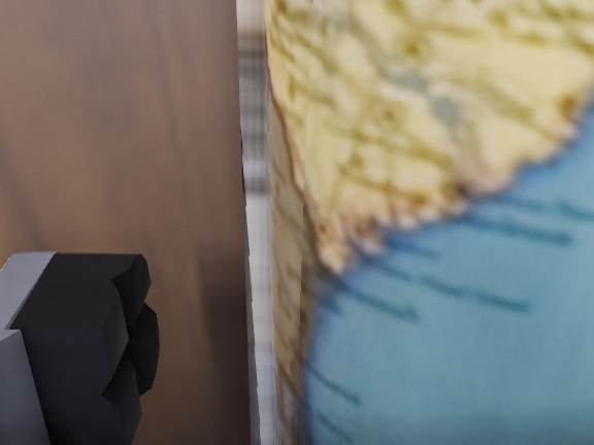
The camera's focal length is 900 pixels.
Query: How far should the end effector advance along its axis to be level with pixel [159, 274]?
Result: 35 mm
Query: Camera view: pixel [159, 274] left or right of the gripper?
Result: left
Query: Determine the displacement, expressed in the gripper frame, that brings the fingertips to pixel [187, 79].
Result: left by 40 mm / up by 14 mm / forward by 36 mm
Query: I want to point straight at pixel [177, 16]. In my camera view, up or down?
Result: up
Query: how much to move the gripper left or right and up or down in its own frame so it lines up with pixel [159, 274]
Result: left by 49 mm / down by 21 mm
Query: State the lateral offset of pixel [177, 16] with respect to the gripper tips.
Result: left by 40 mm
